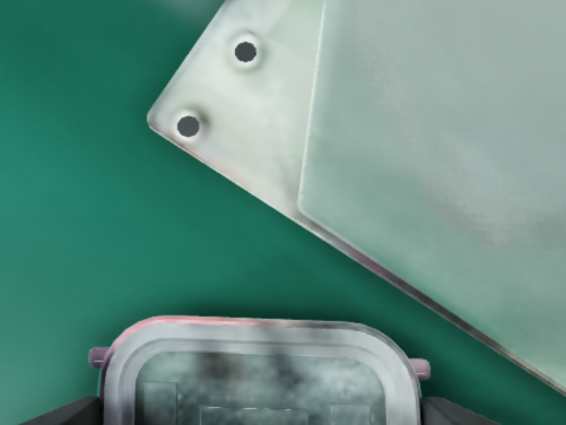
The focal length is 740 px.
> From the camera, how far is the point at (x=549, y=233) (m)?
The camera is 0.069 m from the point at (x=549, y=233).
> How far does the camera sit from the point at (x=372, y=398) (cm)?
It's 10.7 cm away.
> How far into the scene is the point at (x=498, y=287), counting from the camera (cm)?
About 9.3 cm from the camera.
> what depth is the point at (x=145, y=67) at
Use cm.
That's 13.4 cm.
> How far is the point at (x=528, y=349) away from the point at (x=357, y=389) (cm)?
roughly 2.7 cm
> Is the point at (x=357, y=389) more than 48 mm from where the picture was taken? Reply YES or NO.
YES.
